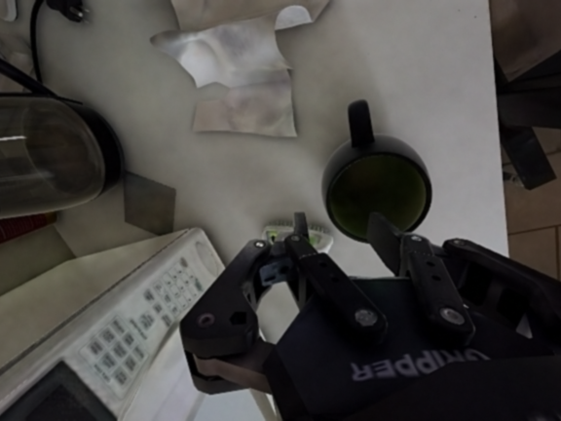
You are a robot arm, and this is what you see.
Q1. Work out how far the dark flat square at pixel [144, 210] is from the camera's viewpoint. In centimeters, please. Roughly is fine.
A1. 42 centimeters.

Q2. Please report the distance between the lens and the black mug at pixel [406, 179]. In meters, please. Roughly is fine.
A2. 0.28 meters.

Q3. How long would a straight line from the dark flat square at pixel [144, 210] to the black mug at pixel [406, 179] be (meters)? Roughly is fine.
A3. 0.43 meters.

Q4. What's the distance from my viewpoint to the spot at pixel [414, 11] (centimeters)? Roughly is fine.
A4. 24 centimeters.

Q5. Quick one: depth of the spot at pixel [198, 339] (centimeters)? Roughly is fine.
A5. 7 centimeters.

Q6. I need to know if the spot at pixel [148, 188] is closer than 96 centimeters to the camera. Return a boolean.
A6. True

